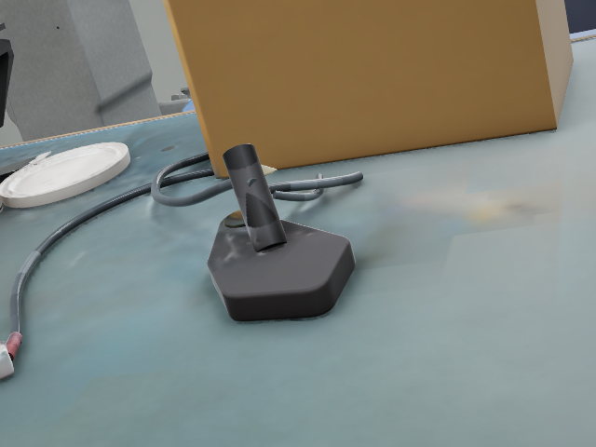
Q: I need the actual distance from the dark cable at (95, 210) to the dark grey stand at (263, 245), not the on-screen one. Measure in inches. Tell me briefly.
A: Around 10.0 in, point to point.
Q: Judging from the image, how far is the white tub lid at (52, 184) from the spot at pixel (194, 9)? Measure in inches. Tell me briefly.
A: ~9.7 in
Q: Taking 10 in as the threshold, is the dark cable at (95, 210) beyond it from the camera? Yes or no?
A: Yes.
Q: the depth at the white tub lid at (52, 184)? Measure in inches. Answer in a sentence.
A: It's 36.5 in away.
